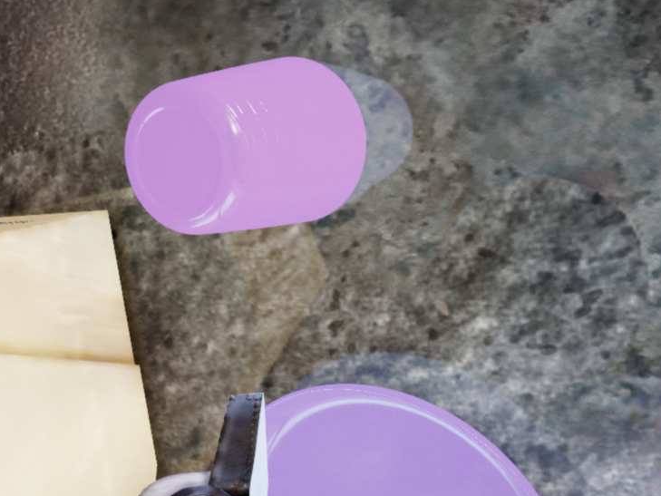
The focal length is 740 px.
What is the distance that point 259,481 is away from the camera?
0.14 meters

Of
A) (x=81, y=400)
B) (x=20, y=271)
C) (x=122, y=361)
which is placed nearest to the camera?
(x=20, y=271)

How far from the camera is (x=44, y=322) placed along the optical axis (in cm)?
36.1

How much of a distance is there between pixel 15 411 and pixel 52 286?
6.2cm

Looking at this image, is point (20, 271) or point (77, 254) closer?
point (20, 271)

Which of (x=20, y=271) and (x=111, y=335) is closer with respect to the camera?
(x=20, y=271)

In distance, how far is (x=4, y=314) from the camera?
0.34m

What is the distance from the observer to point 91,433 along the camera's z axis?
381 mm

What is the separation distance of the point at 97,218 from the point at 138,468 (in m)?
0.14

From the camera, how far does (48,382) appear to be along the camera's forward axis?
1.177 ft

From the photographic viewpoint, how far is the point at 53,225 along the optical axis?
14.49 inches

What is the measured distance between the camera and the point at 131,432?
16.01 inches

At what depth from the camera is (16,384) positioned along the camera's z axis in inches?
13.49

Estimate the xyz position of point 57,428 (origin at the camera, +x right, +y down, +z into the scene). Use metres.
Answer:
(-0.135, 0.089, 0.363)

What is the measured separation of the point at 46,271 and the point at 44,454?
0.291ft

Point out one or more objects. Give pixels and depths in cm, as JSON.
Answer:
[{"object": "purple cup", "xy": [252, 120], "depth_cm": 26.6}]

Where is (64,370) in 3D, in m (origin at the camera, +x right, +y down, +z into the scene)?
(-0.133, 0.061, 0.368)
